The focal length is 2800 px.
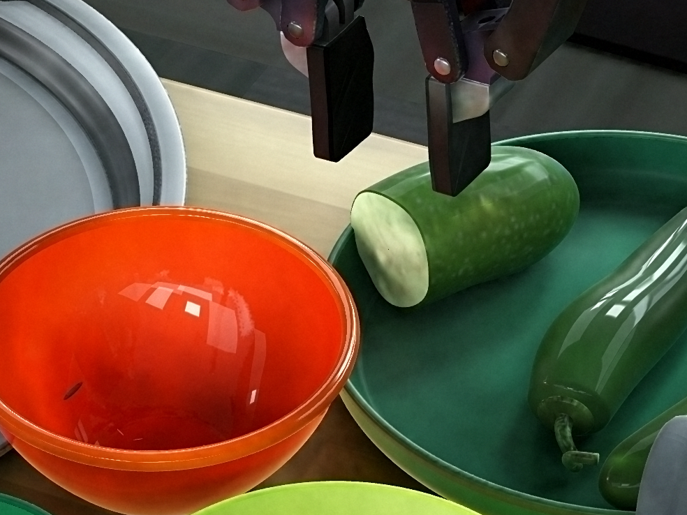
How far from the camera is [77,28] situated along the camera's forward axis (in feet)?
3.17

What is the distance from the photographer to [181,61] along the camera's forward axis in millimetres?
2351

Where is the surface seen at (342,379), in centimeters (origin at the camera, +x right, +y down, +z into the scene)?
(0.0, 3.3, 75.6)

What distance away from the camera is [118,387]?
0.82 meters

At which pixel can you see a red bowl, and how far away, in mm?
(218, 318), 821 mm

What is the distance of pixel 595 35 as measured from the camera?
93.26 inches

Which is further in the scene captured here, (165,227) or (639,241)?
(639,241)

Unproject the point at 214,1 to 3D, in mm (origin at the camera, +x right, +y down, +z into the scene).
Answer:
(-112, -223, 2428)

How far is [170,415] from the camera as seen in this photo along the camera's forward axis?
2.682 feet

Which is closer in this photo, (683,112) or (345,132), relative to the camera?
(345,132)

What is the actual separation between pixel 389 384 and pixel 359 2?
0.12 metres

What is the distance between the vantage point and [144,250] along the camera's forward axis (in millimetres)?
819

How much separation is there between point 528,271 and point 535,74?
4.859 feet

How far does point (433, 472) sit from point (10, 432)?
120 millimetres

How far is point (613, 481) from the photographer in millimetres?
760

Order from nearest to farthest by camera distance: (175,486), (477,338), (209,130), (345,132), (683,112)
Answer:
(175,486) < (345,132) < (477,338) < (209,130) < (683,112)

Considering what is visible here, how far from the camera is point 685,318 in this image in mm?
834

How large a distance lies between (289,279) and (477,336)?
0.236 feet
